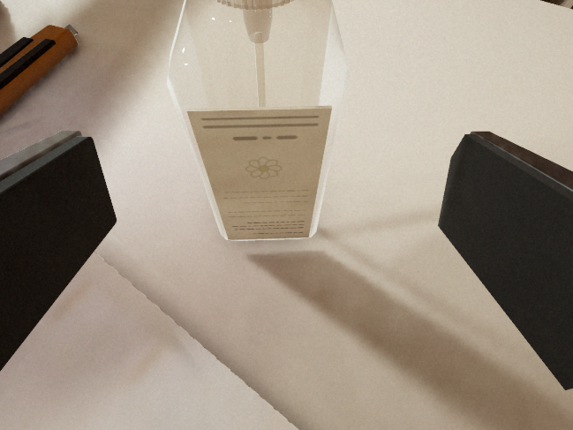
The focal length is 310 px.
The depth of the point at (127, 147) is 7.4in.
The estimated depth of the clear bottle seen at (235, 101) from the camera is 3.1in.
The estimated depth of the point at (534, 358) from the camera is 5.4in.
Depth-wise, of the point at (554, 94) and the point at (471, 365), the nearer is the point at (471, 365).
